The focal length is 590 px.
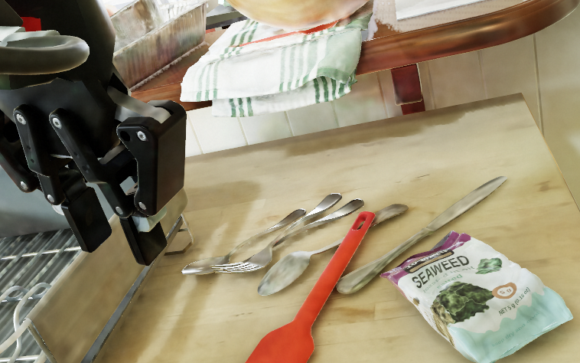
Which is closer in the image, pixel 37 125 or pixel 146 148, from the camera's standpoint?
pixel 146 148

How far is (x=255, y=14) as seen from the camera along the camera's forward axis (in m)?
0.79

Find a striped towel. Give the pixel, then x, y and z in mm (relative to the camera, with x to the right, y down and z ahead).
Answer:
(242, 80), at (-61, -130, 762)

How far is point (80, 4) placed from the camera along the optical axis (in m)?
0.27

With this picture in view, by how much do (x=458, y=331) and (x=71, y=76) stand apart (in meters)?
0.31

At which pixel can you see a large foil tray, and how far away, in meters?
(164, 40), 0.865 meters

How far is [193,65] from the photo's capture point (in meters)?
0.82

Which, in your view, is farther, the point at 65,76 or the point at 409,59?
the point at 409,59

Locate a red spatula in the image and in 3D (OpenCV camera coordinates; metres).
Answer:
[280,345], at (-0.008, 0.142, 0.516)

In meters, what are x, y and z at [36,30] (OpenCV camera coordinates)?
(-0.108, -0.065, 0.258)

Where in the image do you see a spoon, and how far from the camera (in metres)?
(295, 261), 0.604 metres

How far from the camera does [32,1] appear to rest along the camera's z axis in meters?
0.25

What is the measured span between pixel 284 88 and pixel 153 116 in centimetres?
45.7

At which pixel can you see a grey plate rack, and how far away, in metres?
[92, 301], 0.514 metres

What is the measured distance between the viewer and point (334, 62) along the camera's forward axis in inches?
27.71

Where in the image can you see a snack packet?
(483, 279)

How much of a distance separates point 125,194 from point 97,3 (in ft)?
0.33

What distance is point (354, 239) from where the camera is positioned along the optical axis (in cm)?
61.5

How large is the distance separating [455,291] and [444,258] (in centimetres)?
4.9

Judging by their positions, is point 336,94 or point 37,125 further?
point 336,94

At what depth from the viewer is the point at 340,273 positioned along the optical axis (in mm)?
579

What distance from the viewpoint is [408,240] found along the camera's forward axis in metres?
0.60

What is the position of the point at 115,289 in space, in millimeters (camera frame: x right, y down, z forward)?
(-157, 98, 546)
